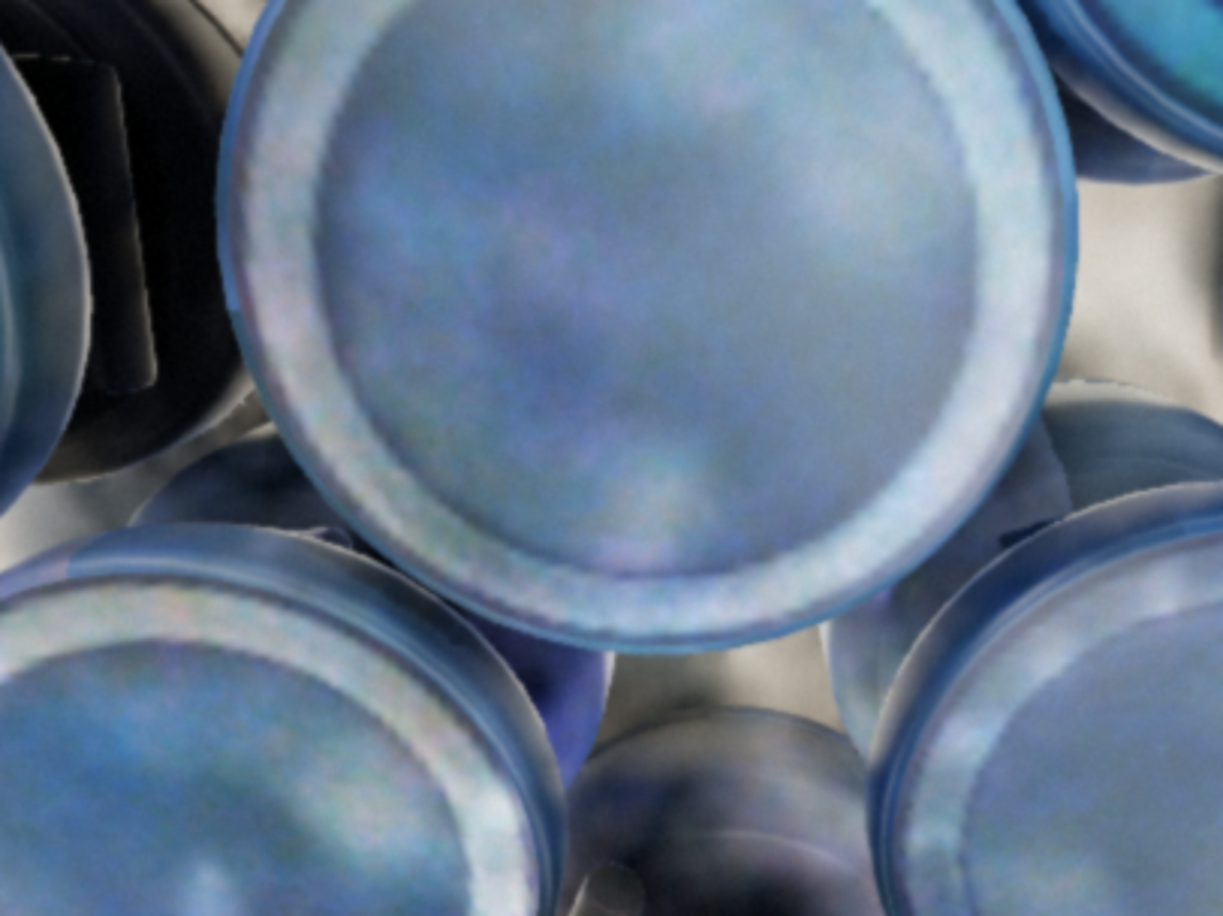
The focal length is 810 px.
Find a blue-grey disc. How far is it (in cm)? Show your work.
Pixel: (700, 112)
Edges: (216, 218), (1077, 218)
Size in pixels = 1077 - 216 = 861 px
Physical size ~ 5.9 cm
Distance = focal length * physical size / size in pixels = 810 * 5.9 / 861 = 5.6 cm
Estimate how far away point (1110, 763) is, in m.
0.07
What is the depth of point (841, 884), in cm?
10.2
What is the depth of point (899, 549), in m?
0.06
